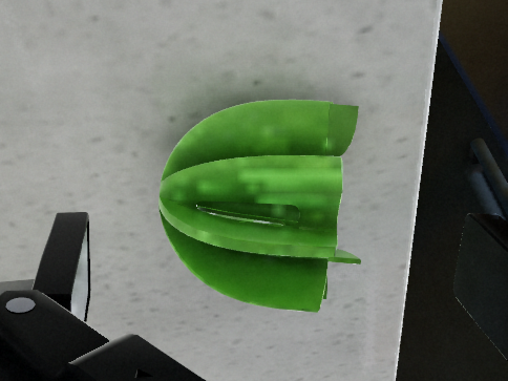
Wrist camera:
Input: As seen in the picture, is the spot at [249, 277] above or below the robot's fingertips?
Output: In the picture, the spot at [249, 277] is below the robot's fingertips.
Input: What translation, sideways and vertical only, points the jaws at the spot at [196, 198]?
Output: Shift it 1.6 cm left and 0.2 cm up.
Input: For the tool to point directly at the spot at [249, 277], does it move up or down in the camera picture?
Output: Go down.
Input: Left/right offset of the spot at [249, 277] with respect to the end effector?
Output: Best guess: 0.2 cm left.
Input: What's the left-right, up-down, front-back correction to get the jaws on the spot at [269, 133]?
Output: To get to the spot at [269, 133]: 0.4 cm right, 1.9 cm up and 1.9 cm forward.
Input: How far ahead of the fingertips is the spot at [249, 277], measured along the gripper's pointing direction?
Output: 0.9 cm or so.
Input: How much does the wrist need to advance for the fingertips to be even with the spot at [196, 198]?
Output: 1.5 cm ahead.
